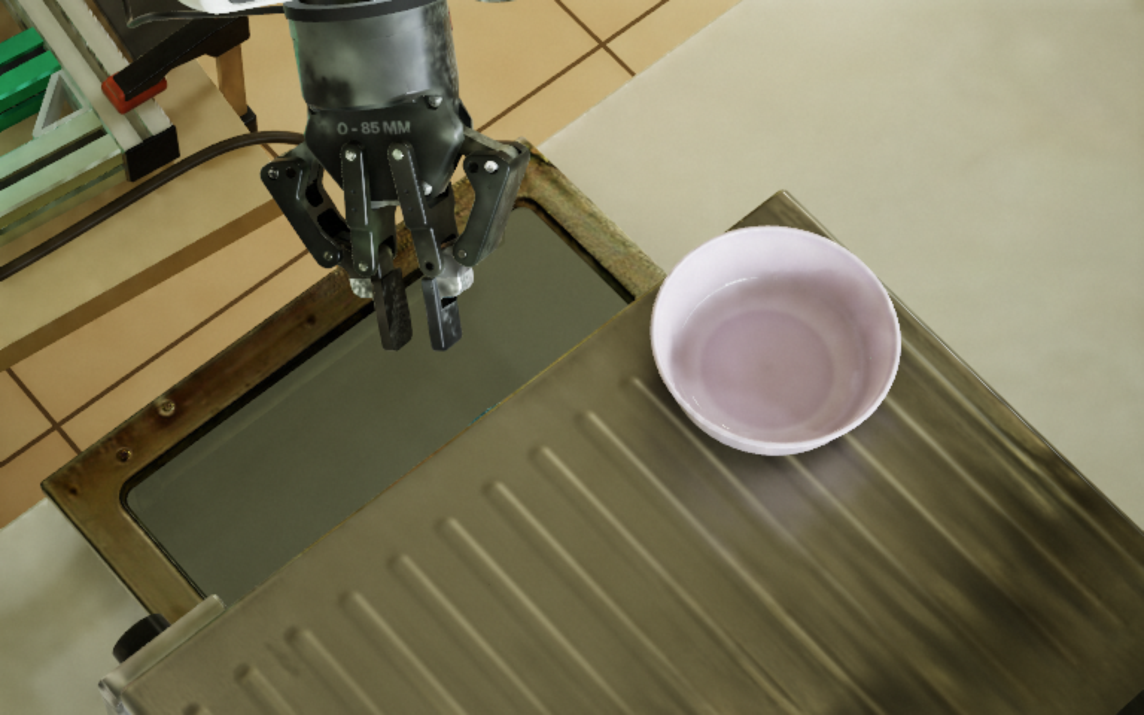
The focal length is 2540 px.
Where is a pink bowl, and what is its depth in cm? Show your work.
Location: (791, 318)
Edge pixels: (669, 390), (881, 284)
Size in pixels = sqrt((881 - 669)^2 + (390 - 284)^2) = 237 px
Real size ≈ 11.2 cm
Distance = focal length * real size / size in pixels = 2540 * 11.2 / 237 = 120.0 cm
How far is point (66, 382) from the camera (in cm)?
251.9
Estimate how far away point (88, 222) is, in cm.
170.5
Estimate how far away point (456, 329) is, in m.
1.24
